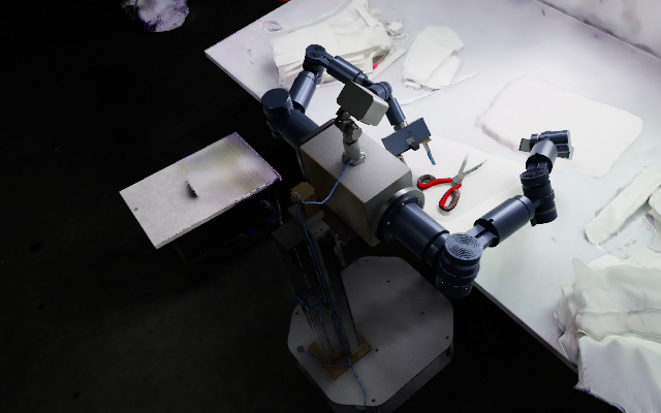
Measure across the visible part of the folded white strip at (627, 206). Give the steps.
Actual size ≈ 8.4 cm
Edges: (615, 195), (634, 213)
Apparent size = √((634 − 615)² + (213 − 195)²) = 26 px
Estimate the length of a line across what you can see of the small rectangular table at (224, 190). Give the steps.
Actual size ≈ 64.4 cm
Edges: (152, 243), (265, 161)
Apparent size = √((265 − 152)² + (243 − 161)²) = 140 px
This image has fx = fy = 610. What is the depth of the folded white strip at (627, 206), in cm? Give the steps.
Depth = focal length × actual size ÷ apparent size = 610 × 8.4 ÷ 26 = 197.1 cm
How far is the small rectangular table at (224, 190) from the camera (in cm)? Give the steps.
Depth = focal length × actual size ÷ apparent size = 610 × 64.4 ÷ 140 = 280.6 cm
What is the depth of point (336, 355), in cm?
224.3
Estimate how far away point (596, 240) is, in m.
1.953
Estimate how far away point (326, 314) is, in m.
2.019
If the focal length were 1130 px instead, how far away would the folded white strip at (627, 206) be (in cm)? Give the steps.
Depth = focal length × actual size ÷ apparent size = 1130 × 8.4 ÷ 26 = 365.1 cm
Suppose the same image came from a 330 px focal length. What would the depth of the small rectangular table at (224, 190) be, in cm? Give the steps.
Depth = focal length × actual size ÷ apparent size = 330 × 64.4 ÷ 140 = 151.8 cm
